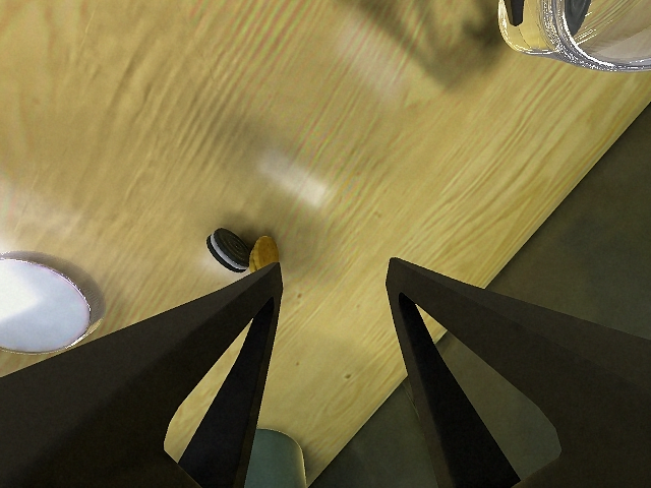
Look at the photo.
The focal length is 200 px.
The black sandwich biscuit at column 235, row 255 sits 15.1 cm from the camera.
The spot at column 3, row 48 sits 12.3 cm from the camera.
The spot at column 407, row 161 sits 19.4 cm from the camera.
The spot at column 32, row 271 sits 14.9 cm from the camera.
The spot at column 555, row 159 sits 22.8 cm from the camera.
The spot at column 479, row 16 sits 17.0 cm from the camera.
